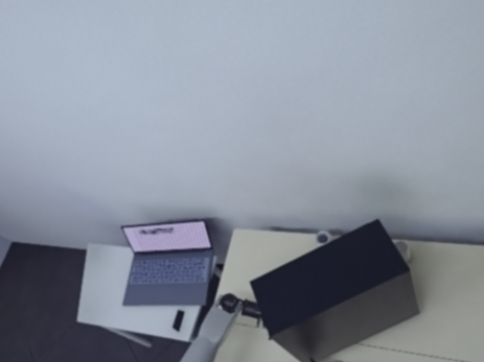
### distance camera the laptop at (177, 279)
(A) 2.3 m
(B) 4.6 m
(A) 2.3 m

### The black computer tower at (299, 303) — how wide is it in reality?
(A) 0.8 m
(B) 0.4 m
(B) 0.4 m

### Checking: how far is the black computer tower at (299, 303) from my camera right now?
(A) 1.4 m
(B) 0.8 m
(A) 1.4 m

